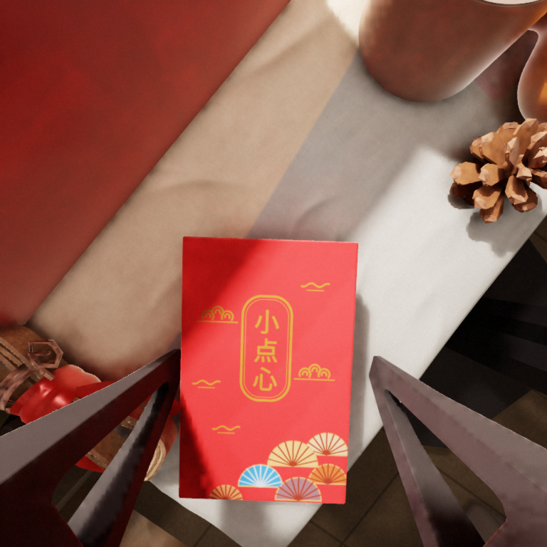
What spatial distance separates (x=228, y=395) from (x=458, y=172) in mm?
167

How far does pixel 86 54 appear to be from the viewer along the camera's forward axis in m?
0.072

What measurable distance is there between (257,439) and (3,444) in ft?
0.265

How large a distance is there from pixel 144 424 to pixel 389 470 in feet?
4.036

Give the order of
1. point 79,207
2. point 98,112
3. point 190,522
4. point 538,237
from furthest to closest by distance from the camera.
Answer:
point 190,522
point 538,237
point 79,207
point 98,112

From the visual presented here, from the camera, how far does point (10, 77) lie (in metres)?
0.062

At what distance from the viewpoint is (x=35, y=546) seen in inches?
1.77

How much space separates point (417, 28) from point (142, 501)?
147.6cm

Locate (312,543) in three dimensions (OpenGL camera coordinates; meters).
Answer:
(0.165, -1.150, -0.903)

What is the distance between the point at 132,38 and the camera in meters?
0.079

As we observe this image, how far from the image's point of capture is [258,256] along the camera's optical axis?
0.092 meters

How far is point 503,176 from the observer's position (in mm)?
111

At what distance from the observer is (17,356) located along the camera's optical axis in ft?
0.378

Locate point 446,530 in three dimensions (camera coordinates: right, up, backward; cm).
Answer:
(5.4, -8.1, -6.7)

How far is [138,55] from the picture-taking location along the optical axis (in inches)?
3.30

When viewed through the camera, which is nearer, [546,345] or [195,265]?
[195,265]

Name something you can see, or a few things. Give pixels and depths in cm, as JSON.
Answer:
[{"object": "brown pine cone", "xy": [491, 174], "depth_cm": 10.9}, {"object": "small red gift box", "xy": [278, 374], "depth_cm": 9.5}]

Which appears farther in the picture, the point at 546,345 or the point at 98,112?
the point at 546,345
